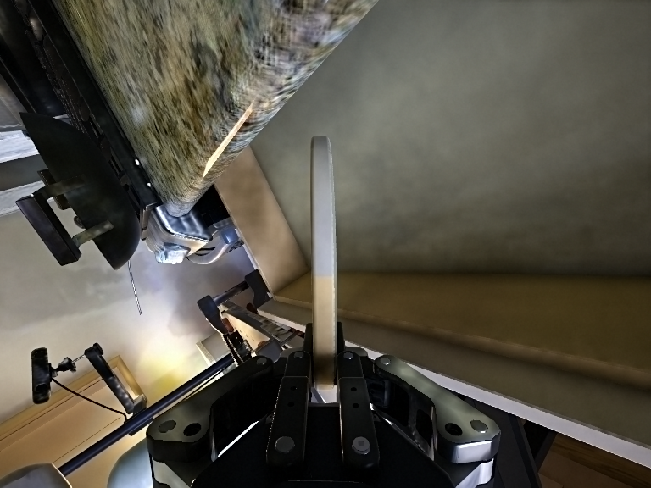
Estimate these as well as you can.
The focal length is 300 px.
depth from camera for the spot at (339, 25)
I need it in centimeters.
10

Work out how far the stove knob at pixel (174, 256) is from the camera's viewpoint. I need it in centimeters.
58

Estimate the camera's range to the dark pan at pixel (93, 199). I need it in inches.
16

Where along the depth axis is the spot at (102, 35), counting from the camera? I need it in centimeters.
29

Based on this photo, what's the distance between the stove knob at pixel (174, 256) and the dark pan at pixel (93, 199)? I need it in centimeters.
19

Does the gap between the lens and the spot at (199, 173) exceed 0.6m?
no

